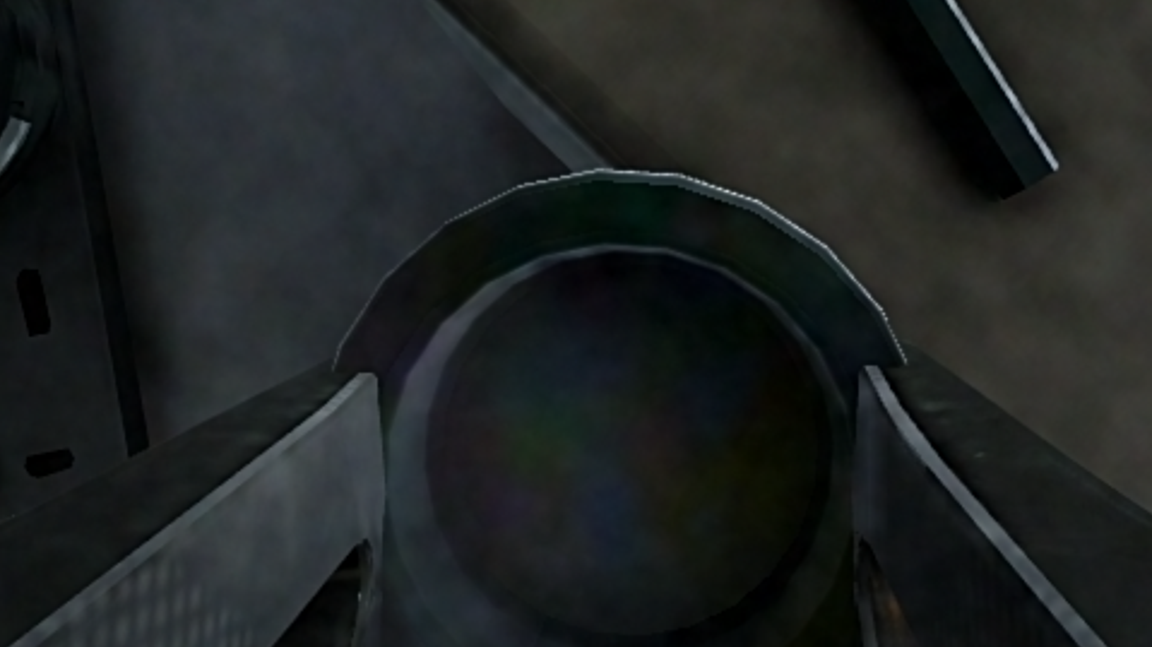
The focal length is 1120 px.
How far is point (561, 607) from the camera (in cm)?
8.5
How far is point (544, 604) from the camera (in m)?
0.085
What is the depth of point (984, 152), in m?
0.133
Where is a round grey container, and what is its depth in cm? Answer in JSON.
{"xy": [609, 624], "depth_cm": 8.5}
